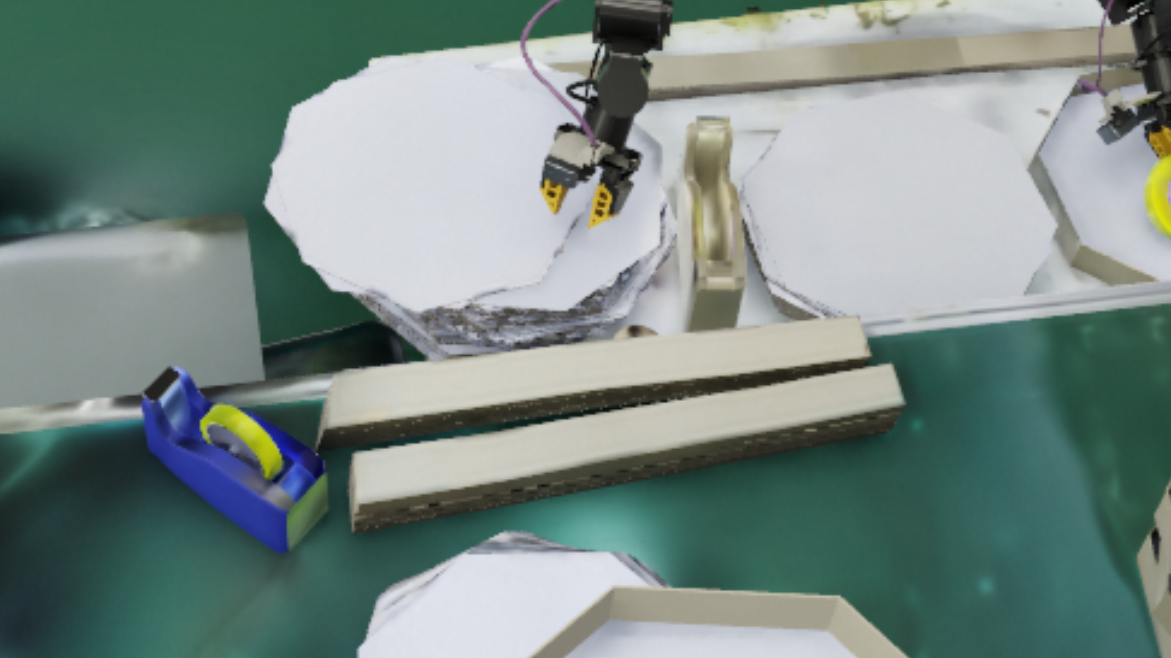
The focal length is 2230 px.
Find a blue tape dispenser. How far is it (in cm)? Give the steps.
Pixel: (246, 449)
Endpoints: (142, 392), (320, 519)
Size in the image = √((320 - 142)² + (519 - 392)²) = 219 px
Real size ≈ 22.9 cm
Distance from the camera = focal length · real size / size in the image = 2230 · 22.9 / 219 = 233.2 cm
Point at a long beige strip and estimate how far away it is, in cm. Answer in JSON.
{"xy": [989, 54], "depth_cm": 296.4}
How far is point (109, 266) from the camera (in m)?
3.05
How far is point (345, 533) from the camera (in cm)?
237.0
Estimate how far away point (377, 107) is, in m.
2.73
